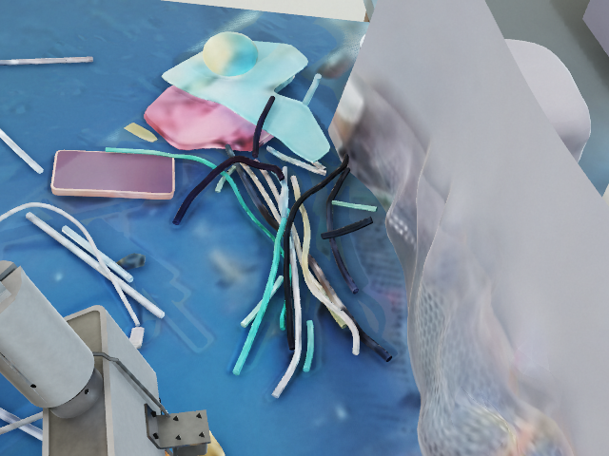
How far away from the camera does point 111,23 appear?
123.2 cm

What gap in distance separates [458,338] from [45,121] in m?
0.594

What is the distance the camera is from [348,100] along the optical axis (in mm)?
1060

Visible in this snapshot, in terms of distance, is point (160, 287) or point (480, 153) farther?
point (160, 287)

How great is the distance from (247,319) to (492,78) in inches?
12.93

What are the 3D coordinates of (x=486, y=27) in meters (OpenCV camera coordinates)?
(0.150, -0.166, 0.700)

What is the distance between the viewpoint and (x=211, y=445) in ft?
2.322

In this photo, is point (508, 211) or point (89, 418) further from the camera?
point (508, 211)

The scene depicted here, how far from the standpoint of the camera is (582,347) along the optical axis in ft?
1.773

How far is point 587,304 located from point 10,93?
78.7cm

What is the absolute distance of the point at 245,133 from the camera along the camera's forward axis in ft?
3.465

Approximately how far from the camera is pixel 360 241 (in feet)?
3.126

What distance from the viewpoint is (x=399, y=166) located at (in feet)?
3.140

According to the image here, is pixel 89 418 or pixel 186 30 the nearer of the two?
pixel 89 418

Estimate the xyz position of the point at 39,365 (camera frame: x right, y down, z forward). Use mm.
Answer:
(-151, 78, 484)

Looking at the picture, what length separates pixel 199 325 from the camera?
821 millimetres

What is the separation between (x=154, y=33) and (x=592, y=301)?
0.868 metres
